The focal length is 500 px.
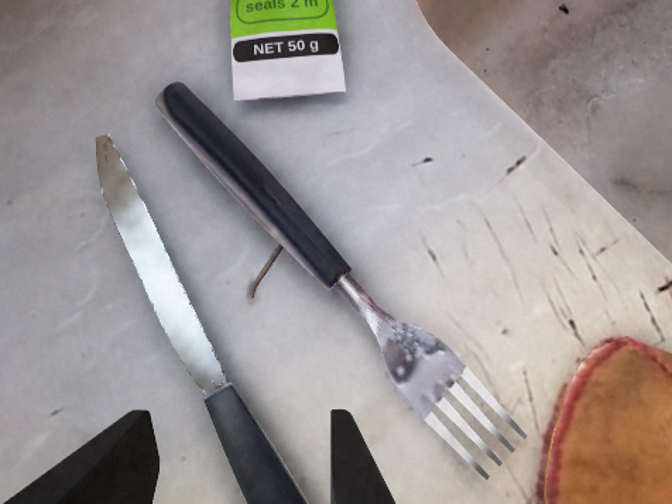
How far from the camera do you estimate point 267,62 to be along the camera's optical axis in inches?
6.58

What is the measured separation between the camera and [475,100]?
174mm

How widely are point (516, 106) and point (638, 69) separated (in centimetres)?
7.6

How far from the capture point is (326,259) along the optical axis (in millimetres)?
154

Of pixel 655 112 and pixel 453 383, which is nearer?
pixel 453 383

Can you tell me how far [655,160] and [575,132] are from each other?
0.153 ft

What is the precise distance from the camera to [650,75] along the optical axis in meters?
0.29

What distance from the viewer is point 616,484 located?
0.478ft

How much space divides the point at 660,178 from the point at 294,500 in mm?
258

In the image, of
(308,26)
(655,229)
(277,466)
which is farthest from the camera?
(655,229)

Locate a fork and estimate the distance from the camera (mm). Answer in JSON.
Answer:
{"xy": [432, 369], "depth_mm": 156}

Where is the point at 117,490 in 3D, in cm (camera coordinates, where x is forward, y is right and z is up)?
(7.3, -3.2, -3.5)

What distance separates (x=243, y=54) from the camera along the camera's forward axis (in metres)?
0.17

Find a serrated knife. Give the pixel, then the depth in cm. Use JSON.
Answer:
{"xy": [264, 501], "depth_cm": 14.1}

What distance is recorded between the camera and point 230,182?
15.8 cm

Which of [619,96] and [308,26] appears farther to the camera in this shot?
[619,96]

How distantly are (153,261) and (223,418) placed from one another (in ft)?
0.18

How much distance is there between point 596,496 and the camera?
0.14 m

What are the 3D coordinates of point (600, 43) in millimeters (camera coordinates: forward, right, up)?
(289, 153, 121)
